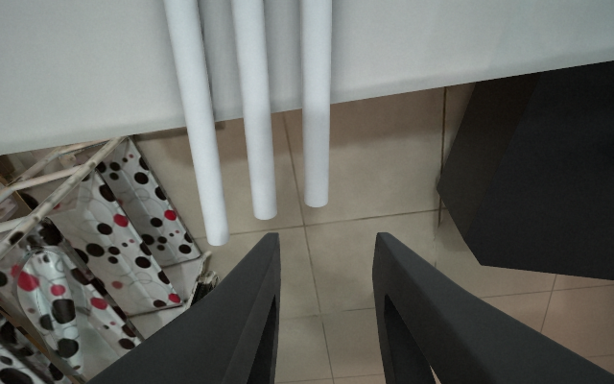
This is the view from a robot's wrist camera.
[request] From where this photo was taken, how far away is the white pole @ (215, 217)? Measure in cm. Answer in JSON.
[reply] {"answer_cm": 17.0}
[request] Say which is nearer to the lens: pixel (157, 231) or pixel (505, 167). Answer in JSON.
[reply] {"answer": "pixel (505, 167)"}
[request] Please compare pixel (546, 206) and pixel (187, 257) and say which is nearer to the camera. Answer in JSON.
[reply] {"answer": "pixel (546, 206)"}
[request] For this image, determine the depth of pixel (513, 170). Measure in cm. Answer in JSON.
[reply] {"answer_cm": 71.3}
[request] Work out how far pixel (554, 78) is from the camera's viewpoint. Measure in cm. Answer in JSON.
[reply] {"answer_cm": 62.3}
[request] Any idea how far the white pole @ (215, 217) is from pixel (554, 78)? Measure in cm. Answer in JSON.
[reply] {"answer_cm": 66.5}
